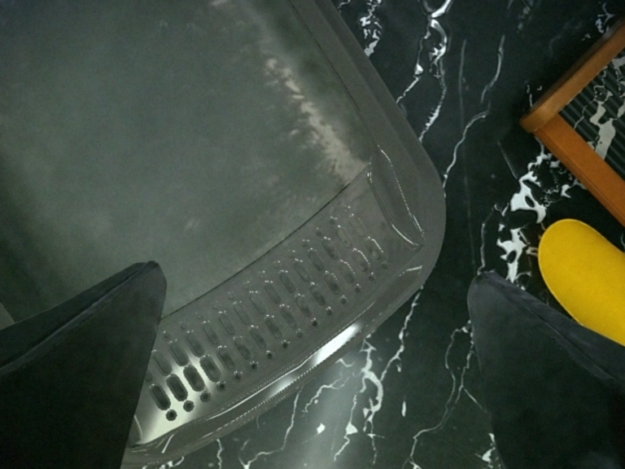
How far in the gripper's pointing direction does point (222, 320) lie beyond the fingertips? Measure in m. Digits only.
0.094
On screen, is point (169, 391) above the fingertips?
no
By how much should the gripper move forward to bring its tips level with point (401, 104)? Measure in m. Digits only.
0.235
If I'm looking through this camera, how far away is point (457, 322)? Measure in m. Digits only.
0.390
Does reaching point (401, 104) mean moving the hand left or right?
right
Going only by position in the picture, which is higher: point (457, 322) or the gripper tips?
the gripper tips
